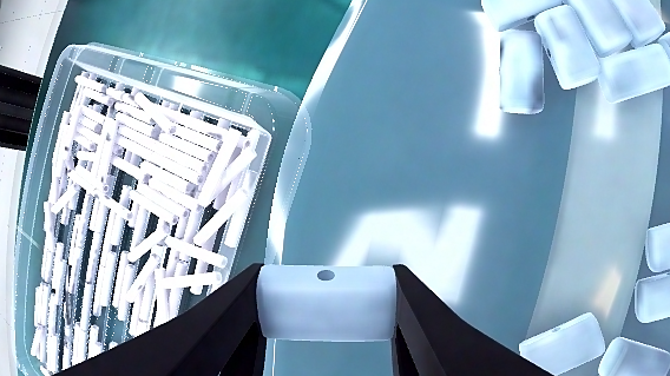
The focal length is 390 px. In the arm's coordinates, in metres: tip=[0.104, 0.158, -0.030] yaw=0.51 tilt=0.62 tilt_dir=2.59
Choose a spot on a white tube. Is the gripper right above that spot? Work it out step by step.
White tube: pixel (109, 136)
Where the gripper would land: (391, 253)
Gap right in the picture: about -0.164 m
Gap up in the picture: about 0.056 m
Picture right, in the arm's axes = (cos(yaw), sin(yaw)) = (cos(0.51), sin(0.51)) = (0.873, 0.488)
Picture up, in the arm's axes = (-sin(yaw), cos(yaw)) = (-0.488, 0.873)
Move = gap right * picture right + gap up * picture up = -0.164 * (0.873, 0.488) + 0.056 * (-0.488, 0.873) = (-0.170, -0.031) m
Goal = tip + move = (0.104, 0.158) + (-0.170, -0.031) = (-0.066, 0.127) m
Distance to move = sqrt((-0.170)^2 + (-0.031)^2) = 0.173 m
Lined up (within 0.02 m)? 0.173 >= 0.02, so no
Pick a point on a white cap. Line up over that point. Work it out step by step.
White cap: pixel (656, 294)
Where the gripper would land: (391, 253)
Gap right in the picture: about 0.111 m
Gap up in the picture: about -0.020 m
Picture right, in the arm's axes = (cos(yaw), sin(yaw)) = (cos(0.51), sin(0.51)) = (0.873, 0.488)
Picture up, in the arm's axes = (-sin(yaw), cos(yaw)) = (-0.488, 0.873)
Move = gap right * picture right + gap up * picture up = 0.111 * (0.873, 0.488) + (-0.020) * (-0.488, 0.873) = (0.107, 0.037) m
Goal = tip + move = (0.104, 0.158) + (0.107, 0.037) = (0.211, 0.195) m
Distance to move = sqrt(0.107^2 + 0.037^2) = 0.113 m
Lined up to begin with (within 0.02 m)? 0.113 >= 0.02, so no
